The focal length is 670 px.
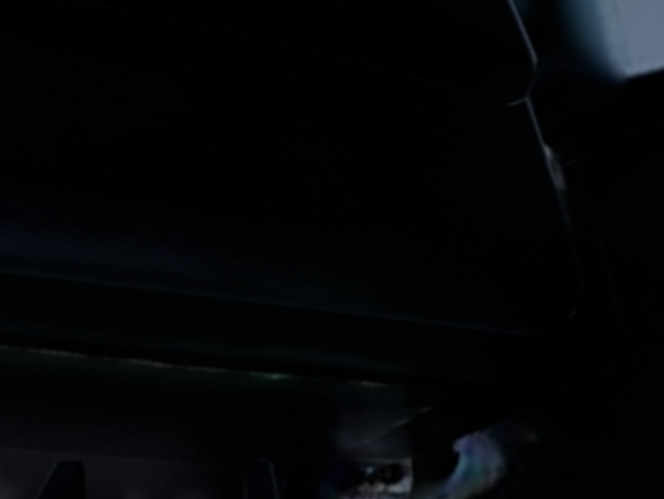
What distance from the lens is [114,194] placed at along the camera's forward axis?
0.11 meters

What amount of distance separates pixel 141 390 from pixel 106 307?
0.150ft

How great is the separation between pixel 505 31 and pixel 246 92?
0.07 m

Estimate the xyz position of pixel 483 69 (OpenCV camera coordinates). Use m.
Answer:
(0.039, -0.045, 0.165)

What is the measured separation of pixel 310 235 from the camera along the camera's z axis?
0.13m

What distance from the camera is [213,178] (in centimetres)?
12.4

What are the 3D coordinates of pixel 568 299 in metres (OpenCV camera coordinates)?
(0.057, 0.011, 0.156)

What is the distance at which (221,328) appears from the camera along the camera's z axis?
13.6cm

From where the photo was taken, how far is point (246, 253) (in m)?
0.12

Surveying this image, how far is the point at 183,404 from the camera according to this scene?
0.578ft

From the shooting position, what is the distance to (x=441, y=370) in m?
0.17

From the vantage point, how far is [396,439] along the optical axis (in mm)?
234

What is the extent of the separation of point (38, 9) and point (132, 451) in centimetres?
16.2

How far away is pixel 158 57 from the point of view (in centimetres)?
13.2

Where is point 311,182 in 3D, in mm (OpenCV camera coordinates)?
(-4, -13, 134)
